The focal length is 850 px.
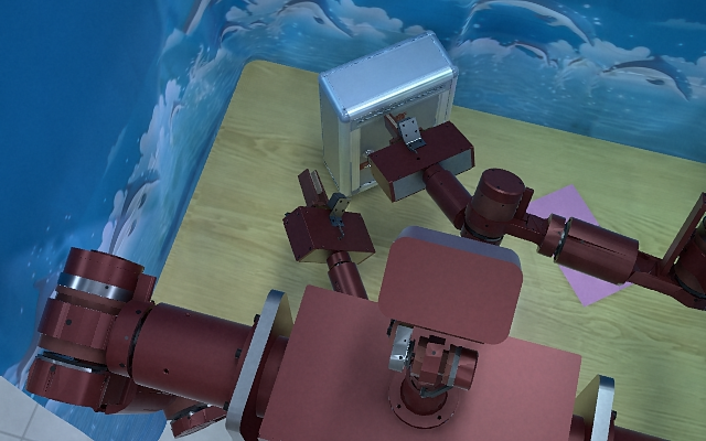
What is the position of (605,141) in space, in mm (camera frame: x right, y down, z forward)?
(483, -151, 1624)

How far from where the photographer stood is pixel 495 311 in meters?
0.671

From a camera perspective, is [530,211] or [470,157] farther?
[530,211]

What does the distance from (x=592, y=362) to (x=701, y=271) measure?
1.376ft

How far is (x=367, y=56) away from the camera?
1370 millimetres

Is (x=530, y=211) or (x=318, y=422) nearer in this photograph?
(x=318, y=422)

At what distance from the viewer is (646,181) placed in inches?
62.44

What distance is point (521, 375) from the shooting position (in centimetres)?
82.8

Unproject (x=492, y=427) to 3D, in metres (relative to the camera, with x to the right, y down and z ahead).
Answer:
(0.133, 0.197, 0.807)

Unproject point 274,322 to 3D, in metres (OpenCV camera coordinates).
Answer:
(-0.082, 0.106, 0.878)

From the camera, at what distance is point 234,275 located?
4.948 feet

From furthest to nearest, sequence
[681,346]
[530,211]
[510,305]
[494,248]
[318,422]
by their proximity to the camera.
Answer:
[530,211] → [681,346] → [318,422] → [494,248] → [510,305]

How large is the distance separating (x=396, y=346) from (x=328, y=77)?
2.396ft

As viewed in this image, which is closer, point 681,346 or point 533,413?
point 533,413

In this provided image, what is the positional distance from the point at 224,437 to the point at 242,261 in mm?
768

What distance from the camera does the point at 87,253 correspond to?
0.927m

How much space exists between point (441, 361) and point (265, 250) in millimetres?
856

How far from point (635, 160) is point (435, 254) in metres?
1.055

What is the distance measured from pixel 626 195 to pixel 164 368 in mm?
999

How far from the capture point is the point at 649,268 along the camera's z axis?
1.119 metres

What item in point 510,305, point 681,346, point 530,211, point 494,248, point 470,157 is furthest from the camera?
point 530,211

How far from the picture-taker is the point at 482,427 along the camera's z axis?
807mm

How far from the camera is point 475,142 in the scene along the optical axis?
162.5cm
